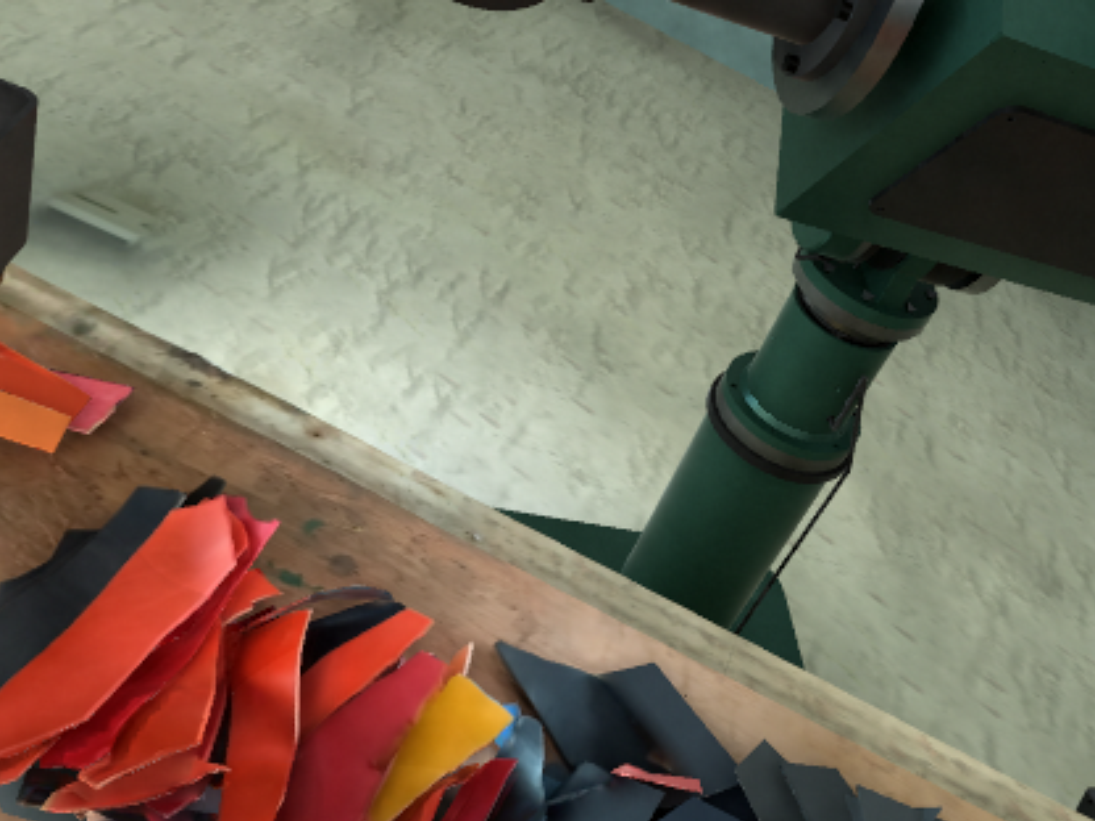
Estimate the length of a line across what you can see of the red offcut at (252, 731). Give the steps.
Actual span: about 3.2 cm
Edge pixels: (229, 729), (296, 737)
Apparent span = sqrt((296 - 229)^2 + (737 - 729)^2) = 67 px
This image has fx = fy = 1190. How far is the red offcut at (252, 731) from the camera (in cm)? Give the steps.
Distance = focal length * actual span / apparent span = 1190 * 3.2 / 67 = 56.8 cm
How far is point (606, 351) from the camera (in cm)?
222.6
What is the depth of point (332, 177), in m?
2.288
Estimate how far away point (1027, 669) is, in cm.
203.7
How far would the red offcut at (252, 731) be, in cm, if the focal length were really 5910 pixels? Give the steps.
Distance = focal length * actual span / apparent span = 5910 * 3.2 / 67 = 282.3 cm
